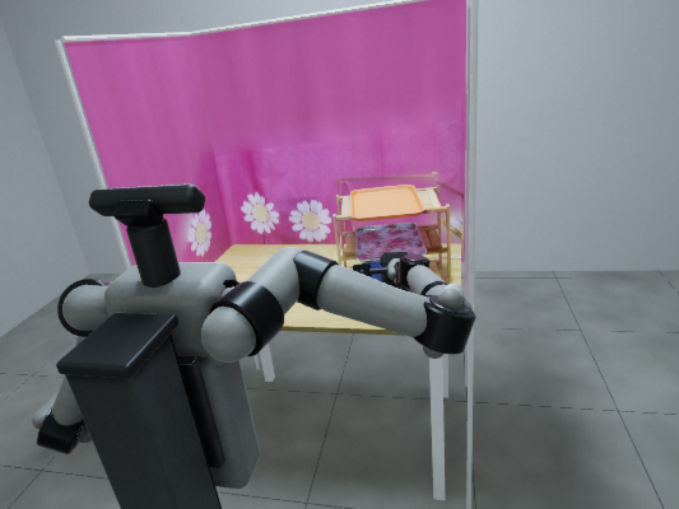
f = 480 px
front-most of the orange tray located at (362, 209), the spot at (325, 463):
The orange tray located at (362, 209).
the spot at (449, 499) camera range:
1.7 m.
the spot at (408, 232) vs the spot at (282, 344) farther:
The spot at (282, 344).
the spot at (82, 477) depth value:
2.0 m.
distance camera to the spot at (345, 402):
2.2 m.
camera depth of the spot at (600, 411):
2.1 m.
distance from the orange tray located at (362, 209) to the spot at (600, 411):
1.4 m.
